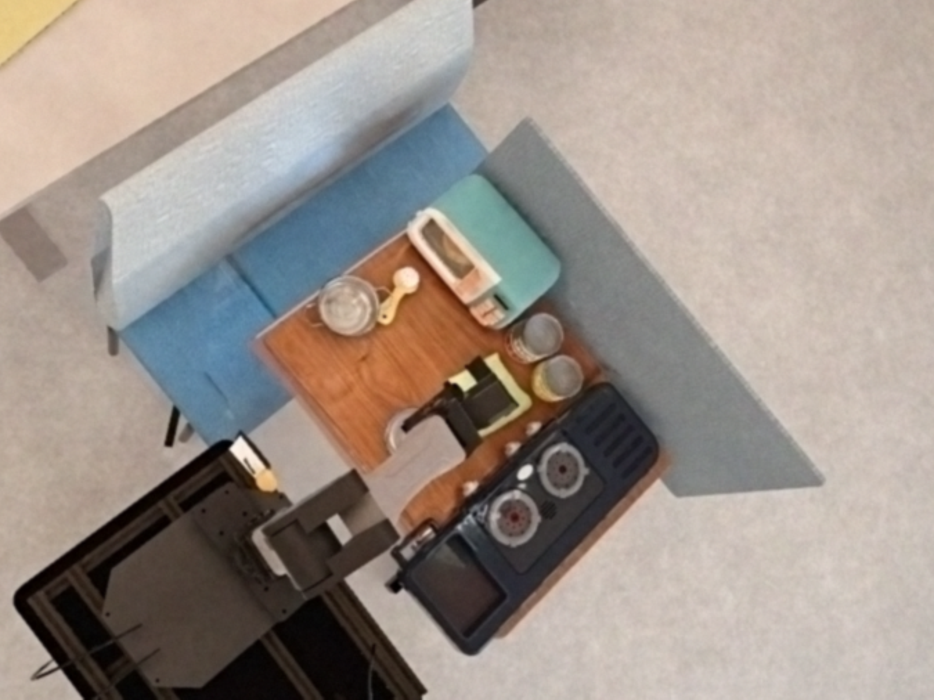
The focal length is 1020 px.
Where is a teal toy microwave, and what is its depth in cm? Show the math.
Location: (507, 262)
Opposite edges: (438, 199), (530, 304)
Apparent span = sqrt((530 - 438)^2 + (304 - 199)^2) = 140 px
Physical span: about 21.1 cm
Depth = focal length * physical span / apparent span = 1020 * 21.1 / 140 = 153.7 cm
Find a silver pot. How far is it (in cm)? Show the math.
Location: (352, 316)
Opposite edges: (323, 285), (372, 327)
Apparent span = sqrt((372 - 323)^2 + (327 - 285)^2) = 65 px
Physical span: about 9.8 cm
Depth = focal length * physical span / apparent span = 1020 * 9.8 / 65 = 153.8 cm
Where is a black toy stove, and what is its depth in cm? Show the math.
Location: (497, 559)
Opposite edges: (422, 610), (646, 424)
Apparent span = sqrt((646 - 422)^2 + (610 - 424)^2) = 291 px
Physical span: about 46.5 cm
Depth = focal length * physical span / apparent span = 1020 * 46.5 / 291 = 163.0 cm
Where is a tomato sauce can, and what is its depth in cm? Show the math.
Location: (534, 334)
Opposite edges: (507, 351), (560, 325)
Apparent span = sqrt((560 - 507)^2 + (351 - 325)^2) = 59 px
Physical span: about 10.0 cm
Depth = focal length * physical span / apparent span = 1020 * 10.0 / 59 = 172.9 cm
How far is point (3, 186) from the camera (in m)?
1.481
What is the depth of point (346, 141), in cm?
166.3
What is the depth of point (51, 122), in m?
1.527
